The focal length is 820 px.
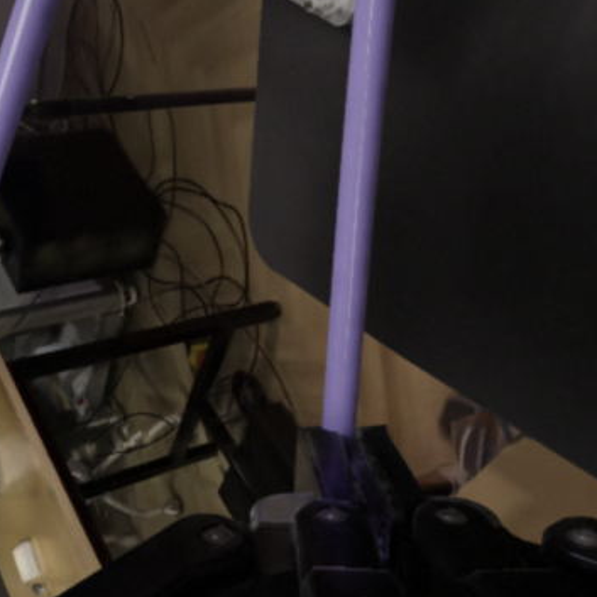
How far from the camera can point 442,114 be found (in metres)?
0.677

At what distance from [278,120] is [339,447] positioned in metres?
0.716

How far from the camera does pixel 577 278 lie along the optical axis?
606 millimetres

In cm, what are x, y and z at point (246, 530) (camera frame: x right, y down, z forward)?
(-0.8, 3.5, 12.1)

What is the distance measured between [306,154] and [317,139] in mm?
22

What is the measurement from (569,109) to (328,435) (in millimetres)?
482

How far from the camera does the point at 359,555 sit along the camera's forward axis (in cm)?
11.6

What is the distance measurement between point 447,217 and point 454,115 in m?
0.077

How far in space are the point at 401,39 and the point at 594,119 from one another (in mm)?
185

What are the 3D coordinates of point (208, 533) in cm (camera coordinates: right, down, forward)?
(-1.3, 3.6, 11.9)

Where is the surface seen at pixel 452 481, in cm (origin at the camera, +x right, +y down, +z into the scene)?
(19.7, 23.9, 107.8)

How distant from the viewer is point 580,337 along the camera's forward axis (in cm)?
61.1

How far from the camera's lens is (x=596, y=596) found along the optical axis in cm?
12.3

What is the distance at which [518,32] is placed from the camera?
612mm

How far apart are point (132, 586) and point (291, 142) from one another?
0.754 meters

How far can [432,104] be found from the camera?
683 mm

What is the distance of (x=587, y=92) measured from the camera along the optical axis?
22.77 inches

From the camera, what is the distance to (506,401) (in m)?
0.674
